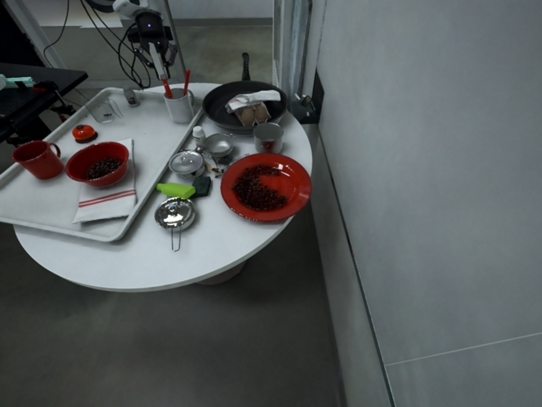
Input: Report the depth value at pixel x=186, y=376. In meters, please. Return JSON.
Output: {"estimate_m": 1.034}
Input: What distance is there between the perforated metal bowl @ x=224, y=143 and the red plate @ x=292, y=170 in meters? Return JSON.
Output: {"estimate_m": 0.257}
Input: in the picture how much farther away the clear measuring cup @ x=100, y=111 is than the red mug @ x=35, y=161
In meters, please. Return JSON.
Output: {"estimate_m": 0.177}
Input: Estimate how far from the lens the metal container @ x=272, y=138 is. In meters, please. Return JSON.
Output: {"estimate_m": 0.839}
